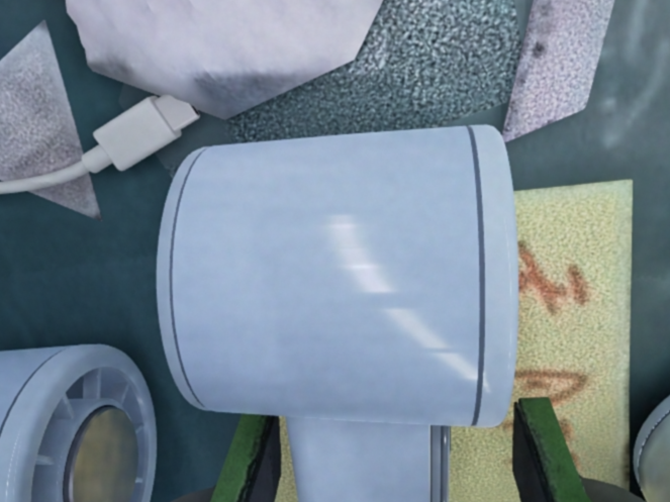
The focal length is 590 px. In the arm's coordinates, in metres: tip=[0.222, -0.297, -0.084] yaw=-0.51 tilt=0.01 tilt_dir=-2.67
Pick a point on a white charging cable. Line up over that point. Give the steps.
White charging cable: at (1, 187)
Going straight down, the gripper lands at: (395, 416)
Gap right in the image: about -0.093 m
Gap up in the image: about 0.065 m
Image right, in the arm's axes = (cos(yaw), sin(yaw)) = (cos(-0.51), sin(-0.51)) = (0.873, -0.488)
Image up, in the arm's axes = (-sin(yaw), cos(yaw)) = (0.488, 0.873)
Move = gap right * image right + gap up * image up = -0.093 * (0.873, -0.488) + 0.065 * (0.488, 0.873) = (-0.049, 0.102) m
Target = tip + move = (0.222, -0.297) + (-0.049, 0.102) = (0.173, -0.195) m
Distance to move = sqrt((-0.049)^2 + 0.102^2) = 0.113 m
Lined up to begin with (within 0.02 m)? 0.113 >= 0.02, so no
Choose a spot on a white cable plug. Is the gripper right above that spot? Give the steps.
White cable plug: at (155, 126)
Going straight down, the gripper lands at: (395, 416)
Gap right in the image: about -0.052 m
Gap up in the image: about 0.079 m
Image right, in the arm's axes = (cos(yaw), sin(yaw)) = (cos(-0.51), sin(-0.51)) = (0.873, -0.488)
Image up, in the arm's axes = (-sin(yaw), cos(yaw)) = (0.488, 0.873)
Move = gap right * image right + gap up * image up = -0.052 * (0.873, -0.488) + 0.079 * (0.488, 0.873) = (-0.007, 0.094) m
Target = tip + move = (0.222, -0.297) + (-0.007, 0.094) = (0.215, -0.203) m
Distance to move = sqrt((-0.007)^2 + 0.094^2) = 0.094 m
Lined up (within 0.02 m)? 0.094 >= 0.02, so no
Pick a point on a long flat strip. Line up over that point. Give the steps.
Long flat strip: at (554, 23)
Going straight down, the gripper lands at: (395, 416)
Gap right in the image: about 0.038 m
Gap up in the image: about 0.096 m
Image right, in the arm's axes = (cos(yaw), sin(yaw)) = (cos(-0.51), sin(-0.51)) = (0.873, -0.488)
Image up, in the arm's axes = (-sin(yaw), cos(yaw)) = (0.488, 0.873)
Move = gap right * image right + gap up * image up = 0.038 * (0.873, -0.488) + 0.096 * (0.488, 0.873) = (0.080, 0.065) m
Target = tip + move = (0.222, -0.297) + (0.080, 0.065) = (0.302, -0.232) m
Distance to move = sqrt(0.080^2 + 0.065^2) = 0.103 m
Lined up to begin with (within 0.02 m)? 0.103 >= 0.02, so no
